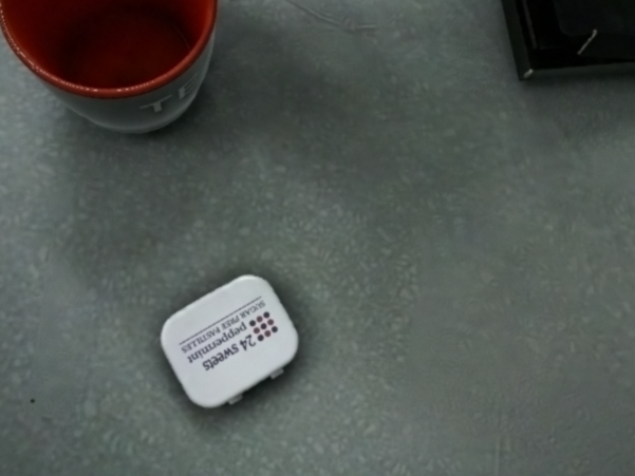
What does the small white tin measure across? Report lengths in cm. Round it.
It measures about 6 centimetres.
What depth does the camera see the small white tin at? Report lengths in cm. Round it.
The small white tin sits about 32 centimetres away.
